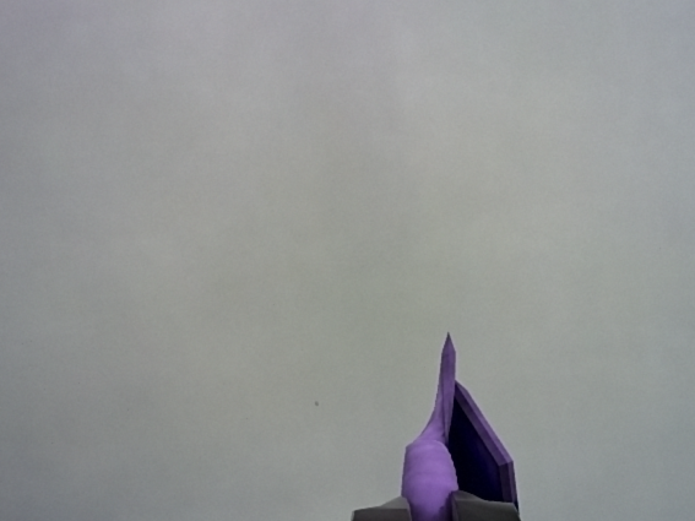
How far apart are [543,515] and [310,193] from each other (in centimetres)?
28.4

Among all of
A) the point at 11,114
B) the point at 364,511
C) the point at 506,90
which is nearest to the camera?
the point at 364,511

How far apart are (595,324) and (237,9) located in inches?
11.94

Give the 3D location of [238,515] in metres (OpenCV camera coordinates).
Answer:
(-0.081, 0.189, 0.689)

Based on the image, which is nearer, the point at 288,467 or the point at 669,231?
the point at 669,231

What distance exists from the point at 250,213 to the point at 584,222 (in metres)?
0.215

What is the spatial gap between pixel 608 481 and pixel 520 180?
8.85 inches

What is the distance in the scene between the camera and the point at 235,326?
2.102 feet

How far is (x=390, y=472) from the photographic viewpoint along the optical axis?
66.2 centimetres

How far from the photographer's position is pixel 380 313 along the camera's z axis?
2.050 ft

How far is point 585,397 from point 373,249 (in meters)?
0.176

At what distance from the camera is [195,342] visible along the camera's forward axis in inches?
25.52

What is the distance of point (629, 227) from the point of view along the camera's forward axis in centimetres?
58.6

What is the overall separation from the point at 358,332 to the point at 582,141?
7.59 inches

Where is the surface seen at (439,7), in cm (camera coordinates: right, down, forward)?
(5.5, -15.0, 55.9)

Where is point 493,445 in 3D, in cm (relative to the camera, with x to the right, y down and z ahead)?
(3.8, 4.9, 24.3)

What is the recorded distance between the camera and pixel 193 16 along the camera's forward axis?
57.8cm

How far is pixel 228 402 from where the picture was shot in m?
0.660

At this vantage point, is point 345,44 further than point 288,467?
No

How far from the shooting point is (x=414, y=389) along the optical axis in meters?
0.639

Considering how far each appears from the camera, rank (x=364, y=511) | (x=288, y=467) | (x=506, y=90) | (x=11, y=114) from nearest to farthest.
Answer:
1. (x=364, y=511)
2. (x=506, y=90)
3. (x=11, y=114)
4. (x=288, y=467)

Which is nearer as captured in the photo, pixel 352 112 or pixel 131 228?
pixel 352 112

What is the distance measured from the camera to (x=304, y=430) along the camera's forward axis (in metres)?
0.660
